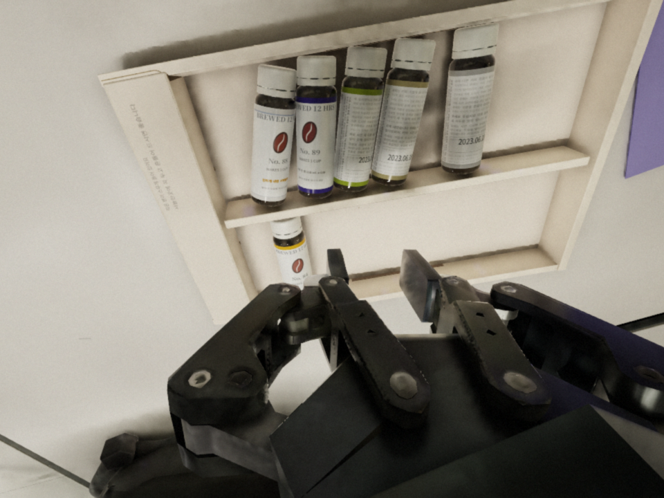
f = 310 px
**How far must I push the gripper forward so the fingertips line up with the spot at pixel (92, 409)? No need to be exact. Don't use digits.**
Eleven centimetres.

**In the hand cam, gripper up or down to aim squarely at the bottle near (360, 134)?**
Up.

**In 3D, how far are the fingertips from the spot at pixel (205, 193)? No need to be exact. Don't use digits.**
Eleven centimetres.

